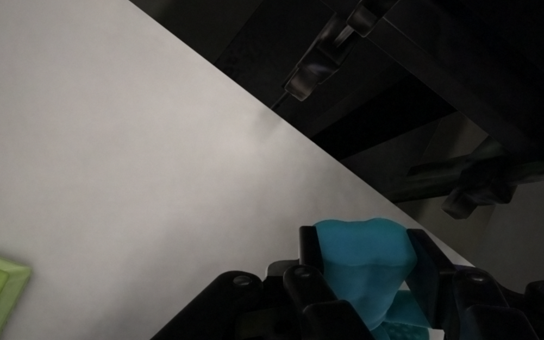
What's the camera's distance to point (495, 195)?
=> 32.4 centimetres.
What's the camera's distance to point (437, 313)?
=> 12.9 centimetres.
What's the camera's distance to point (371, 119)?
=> 54.8 centimetres.
